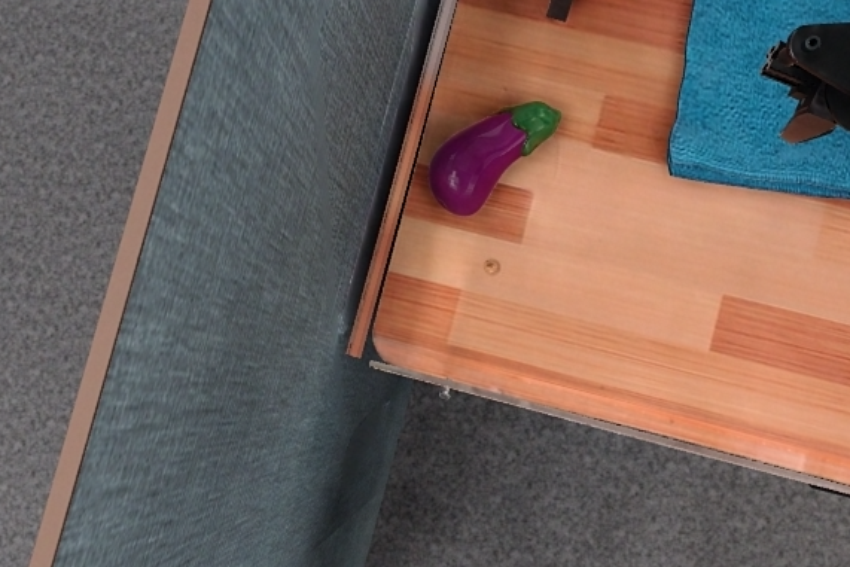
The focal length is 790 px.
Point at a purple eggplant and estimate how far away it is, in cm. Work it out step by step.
Location: (480, 167)
Endpoints: (437, 200), (535, 101)
Span in the image = sqrt((535 - 437)^2 + (200 - 101)^2) = 139 px
Real span: about 7.2 cm
Distance = focal length * real span / span in the image = 790 * 7.2 / 139 = 40.9 cm
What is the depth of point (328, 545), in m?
0.639
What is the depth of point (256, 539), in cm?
38.8
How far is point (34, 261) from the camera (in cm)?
107.5
